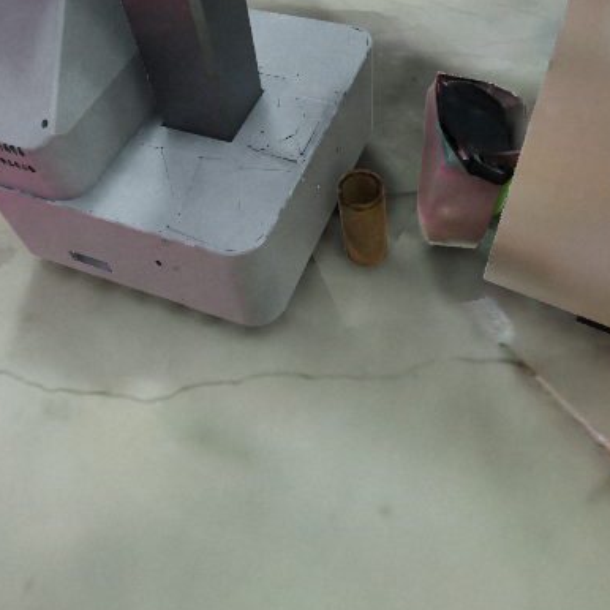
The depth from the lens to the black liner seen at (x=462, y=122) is 84.0 cm.
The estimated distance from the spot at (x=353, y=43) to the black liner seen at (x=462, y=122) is 27.9 cm.
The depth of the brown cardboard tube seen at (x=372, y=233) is 99.7 cm.
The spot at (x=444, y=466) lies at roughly 88.4 cm from the camera.
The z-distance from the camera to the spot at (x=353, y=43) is 100.6 cm.
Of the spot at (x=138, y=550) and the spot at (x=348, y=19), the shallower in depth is the spot at (x=138, y=550).
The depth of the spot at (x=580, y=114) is 60.5 cm.
